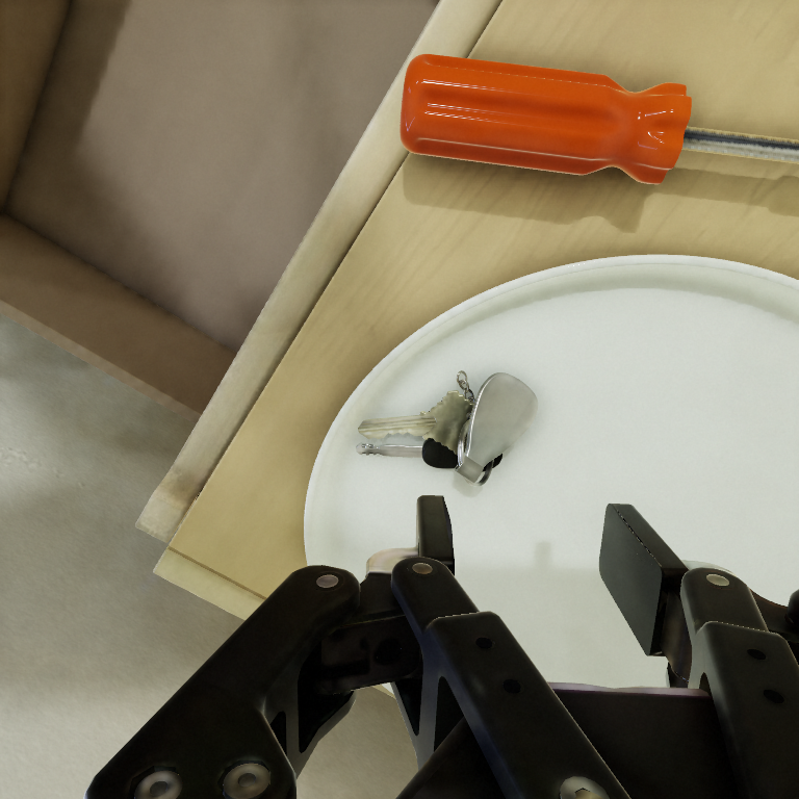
1. Must the jaws be moved left so they line up with point column 59, row 763? (yes/no)
Yes.
2. Work out how far the gripper fingertips are from the keys at column 512, row 410. Use centimetres. Digits only.
7.6
3. I need to point straight at the orange screwdriver at column 487, row 96. How much left/right, how much up/down (centimetres)?
left by 0.9, up by 11.9
4. Looking down the gripper's axis, how far ahead of the tips is the orange screwdriver at column 487, row 96 (centimetres)? Digits only.
4.1
